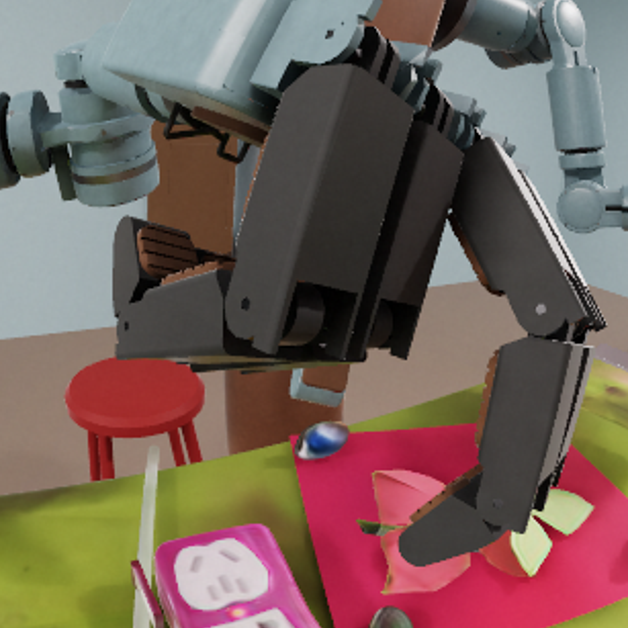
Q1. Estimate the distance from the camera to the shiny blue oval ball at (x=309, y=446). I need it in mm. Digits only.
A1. 327

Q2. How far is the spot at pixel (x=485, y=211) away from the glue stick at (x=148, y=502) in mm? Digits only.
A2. 245

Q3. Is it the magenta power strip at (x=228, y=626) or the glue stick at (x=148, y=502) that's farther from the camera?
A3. glue stick

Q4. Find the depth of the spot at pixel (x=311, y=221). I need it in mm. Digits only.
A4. 82

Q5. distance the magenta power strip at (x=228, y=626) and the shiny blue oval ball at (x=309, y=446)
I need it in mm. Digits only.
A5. 164

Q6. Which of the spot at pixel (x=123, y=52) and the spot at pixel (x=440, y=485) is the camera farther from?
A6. spot at pixel (x=440, y=485)

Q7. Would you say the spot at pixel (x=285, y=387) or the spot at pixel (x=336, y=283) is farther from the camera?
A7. spot at pixel (x=285, y=387)

